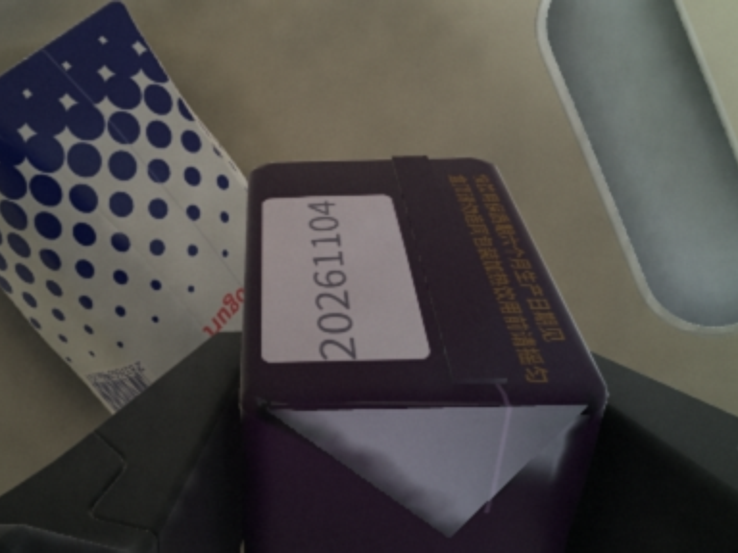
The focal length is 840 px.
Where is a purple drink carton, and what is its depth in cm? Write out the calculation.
Position in the image: (371, 446)
Edge pixels: (242, 354), (589, 354)
Size in the image = 589 - 242 = 347 px
True size: about 3.2 cm
Depth = focal length * true size / size in the image = 840 * 3.2 / 347 = 7.7 cm
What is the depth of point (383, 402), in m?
0.07
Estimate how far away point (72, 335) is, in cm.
16.7
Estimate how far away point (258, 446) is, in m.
0.07
